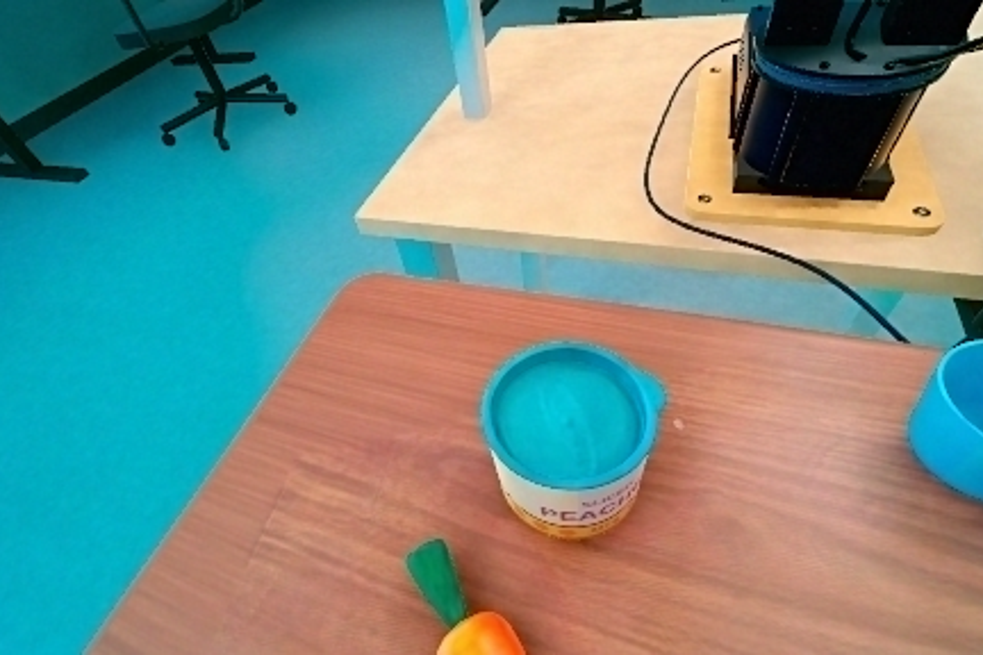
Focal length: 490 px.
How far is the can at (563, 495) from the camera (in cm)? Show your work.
True size ≈ 5.0 cm
Endpoints: (505, 494), (634, 497)
Apparent size = √((634 - 505)² + (497 - 494)²) = 129 px
Distance = focal length × true size / apparent size = 490 × 5.0 / 129 = 19.0 cm
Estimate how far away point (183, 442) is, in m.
1.148
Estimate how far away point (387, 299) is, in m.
0.321
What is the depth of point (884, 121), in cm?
26.9
